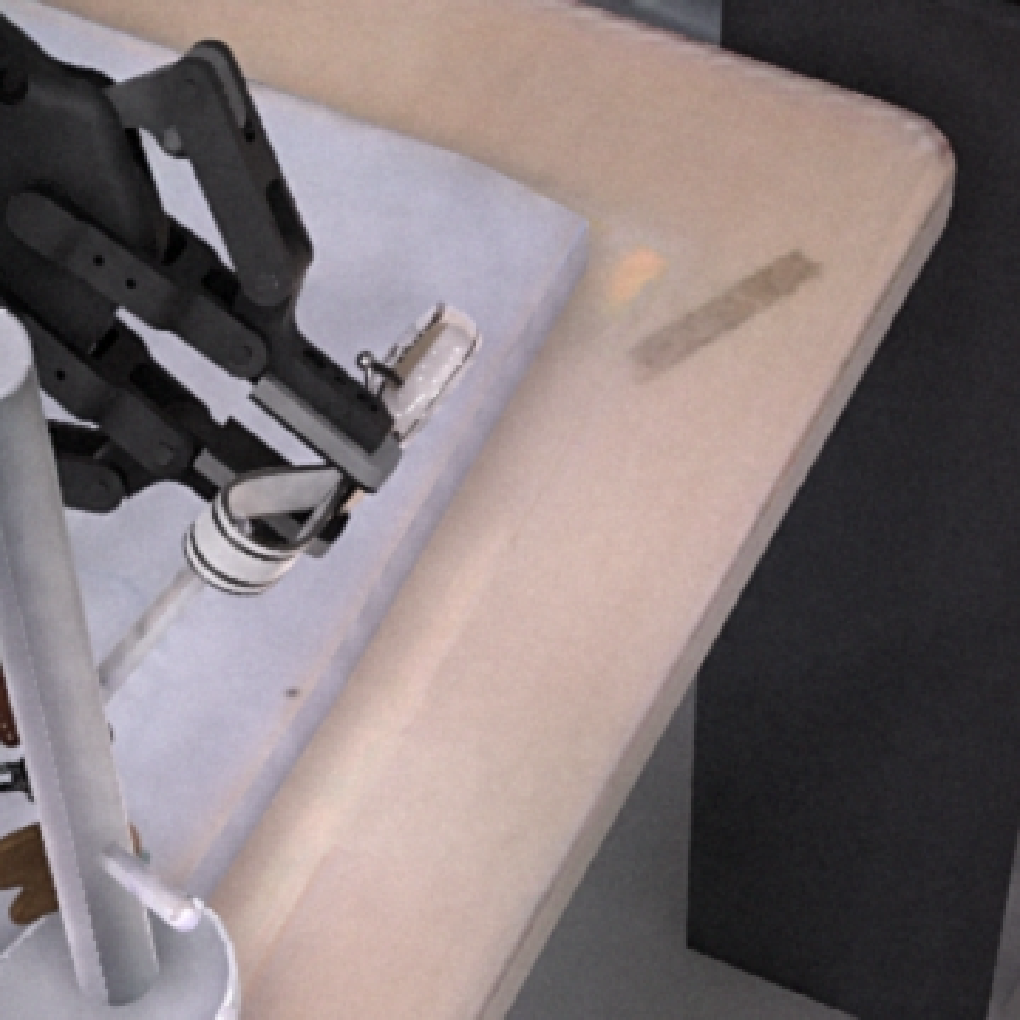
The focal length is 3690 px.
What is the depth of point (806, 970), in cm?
162.4
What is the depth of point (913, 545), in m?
1.35
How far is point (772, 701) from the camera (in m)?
1.48
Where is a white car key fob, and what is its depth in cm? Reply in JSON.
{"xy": [216, 556], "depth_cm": 80.4}
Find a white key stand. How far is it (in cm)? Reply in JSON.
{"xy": [174, 939], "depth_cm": 93.2}
